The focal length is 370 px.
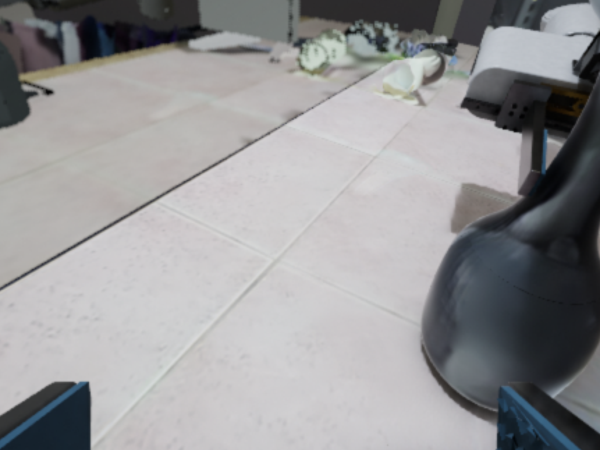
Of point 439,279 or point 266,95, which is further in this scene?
point 266,95

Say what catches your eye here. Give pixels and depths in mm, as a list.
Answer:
- white trumpet shaped ornament (429, 71): 760 mm

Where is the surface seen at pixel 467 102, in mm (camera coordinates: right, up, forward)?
(139, 102, 299)

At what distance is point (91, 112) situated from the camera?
31.2 centimetres

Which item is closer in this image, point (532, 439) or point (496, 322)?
point (532, 439)

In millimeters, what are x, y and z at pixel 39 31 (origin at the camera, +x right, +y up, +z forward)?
(-179, 133, 260)

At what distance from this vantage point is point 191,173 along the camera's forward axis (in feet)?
1.46

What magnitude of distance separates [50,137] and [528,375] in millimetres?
373

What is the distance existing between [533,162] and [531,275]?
6.8 cm

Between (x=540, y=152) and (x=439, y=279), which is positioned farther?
(x=439, y=279)

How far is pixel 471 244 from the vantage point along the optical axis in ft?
0.82

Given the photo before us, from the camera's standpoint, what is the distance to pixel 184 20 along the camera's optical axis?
1.173 feet

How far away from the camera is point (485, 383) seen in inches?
9.09

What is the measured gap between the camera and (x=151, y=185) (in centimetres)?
39.8

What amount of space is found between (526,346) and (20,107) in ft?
1.22

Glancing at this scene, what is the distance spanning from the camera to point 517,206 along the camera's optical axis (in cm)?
23.7

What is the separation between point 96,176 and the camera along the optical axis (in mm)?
338

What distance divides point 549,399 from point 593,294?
18.9cm
